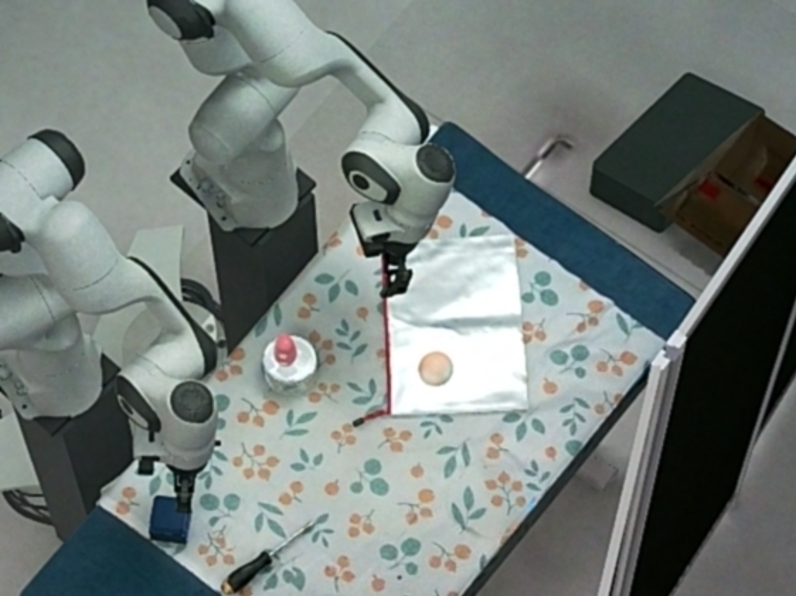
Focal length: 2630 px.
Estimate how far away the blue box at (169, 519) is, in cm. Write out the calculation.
Actual size: about 6.9 cm
Endpoints: (150, 516), (189, 523)
Size in the image = sqrt((189 - 150)^2 + (523 - 516)^2) = 40 px
Distance from the camera = focal length * actual size / size in the image = 2630 * 6.9 / 40 = 453.7 cm
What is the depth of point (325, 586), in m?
4.45
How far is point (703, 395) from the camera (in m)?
4.02
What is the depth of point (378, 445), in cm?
455.3
